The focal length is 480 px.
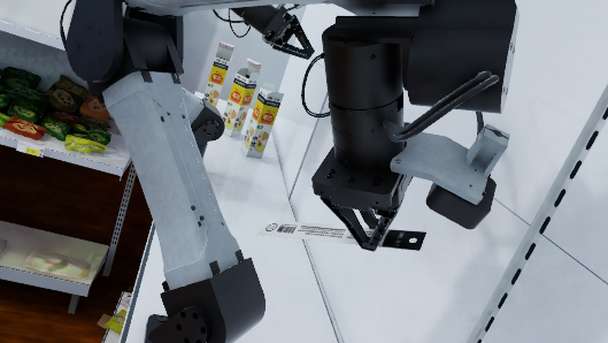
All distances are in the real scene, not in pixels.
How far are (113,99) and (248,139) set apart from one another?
0.826 m

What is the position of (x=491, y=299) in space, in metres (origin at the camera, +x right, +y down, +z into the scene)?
(0.162, 0.111, 0.421)

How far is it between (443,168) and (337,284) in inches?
16.30

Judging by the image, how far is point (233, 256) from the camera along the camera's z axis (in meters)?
0.443

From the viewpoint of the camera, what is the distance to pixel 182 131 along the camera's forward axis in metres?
0.440

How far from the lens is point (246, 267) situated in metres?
0.447

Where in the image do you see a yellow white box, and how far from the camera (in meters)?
(240, 88), 1.311 meters

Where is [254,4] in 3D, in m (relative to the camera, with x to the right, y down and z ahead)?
(-0.041, -0.137, 0.386)

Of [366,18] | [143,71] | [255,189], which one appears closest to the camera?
[366,18]

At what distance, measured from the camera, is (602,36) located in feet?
1.240

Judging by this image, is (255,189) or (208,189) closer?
(208,189)

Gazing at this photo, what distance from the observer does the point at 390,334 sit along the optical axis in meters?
0.555

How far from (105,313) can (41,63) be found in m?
1.095

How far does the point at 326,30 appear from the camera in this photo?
35.0 cm

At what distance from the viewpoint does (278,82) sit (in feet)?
7.463

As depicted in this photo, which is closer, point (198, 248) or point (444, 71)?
point (444, 71)

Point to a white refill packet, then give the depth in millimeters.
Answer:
(340, 236), 472 millimeters

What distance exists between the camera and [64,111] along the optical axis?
183.9 cm

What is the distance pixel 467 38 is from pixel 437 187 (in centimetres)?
11.1
